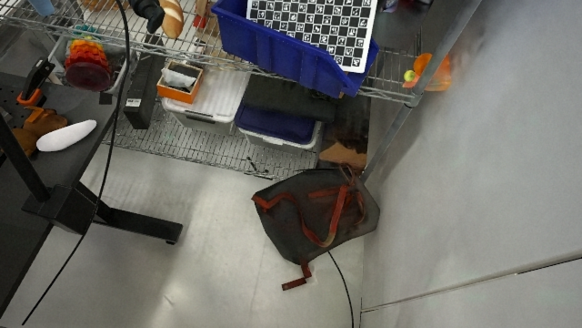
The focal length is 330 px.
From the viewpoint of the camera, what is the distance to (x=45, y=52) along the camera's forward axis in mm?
1408

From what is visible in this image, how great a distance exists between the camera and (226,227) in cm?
136.5

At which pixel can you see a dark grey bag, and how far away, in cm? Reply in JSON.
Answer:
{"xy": [289, 219], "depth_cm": 122.8}

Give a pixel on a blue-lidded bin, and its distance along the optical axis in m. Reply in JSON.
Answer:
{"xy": [278, 132], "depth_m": 1.207}

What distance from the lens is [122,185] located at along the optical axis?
55.72 inches

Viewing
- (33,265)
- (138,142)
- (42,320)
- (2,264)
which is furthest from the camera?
(138,142)

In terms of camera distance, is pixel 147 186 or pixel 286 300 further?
pixel 147 186

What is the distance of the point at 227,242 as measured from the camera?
52.60 inches

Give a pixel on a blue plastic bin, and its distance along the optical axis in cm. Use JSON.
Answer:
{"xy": [316, 70], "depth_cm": 72.3}

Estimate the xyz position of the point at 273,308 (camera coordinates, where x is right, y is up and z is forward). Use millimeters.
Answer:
(-66, -540, 1235)

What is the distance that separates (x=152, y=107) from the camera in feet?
4.69

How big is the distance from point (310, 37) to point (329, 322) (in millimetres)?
1004

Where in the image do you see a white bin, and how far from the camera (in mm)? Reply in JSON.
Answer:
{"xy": [225, 94], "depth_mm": 1292}

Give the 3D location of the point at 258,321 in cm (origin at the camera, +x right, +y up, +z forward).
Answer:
(-11.9, -57.6, 121.2)

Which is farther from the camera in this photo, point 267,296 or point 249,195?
point 249,195

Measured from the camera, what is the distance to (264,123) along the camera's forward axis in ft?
4.03

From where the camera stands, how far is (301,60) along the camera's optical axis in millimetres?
720

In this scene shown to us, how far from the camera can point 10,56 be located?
4.142ft

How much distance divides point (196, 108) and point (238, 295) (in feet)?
2.37

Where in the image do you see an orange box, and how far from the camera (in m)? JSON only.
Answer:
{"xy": [170, 92], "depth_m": 1.222}

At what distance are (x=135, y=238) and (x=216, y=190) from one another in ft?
1.21

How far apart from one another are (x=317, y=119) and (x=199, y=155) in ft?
1.97
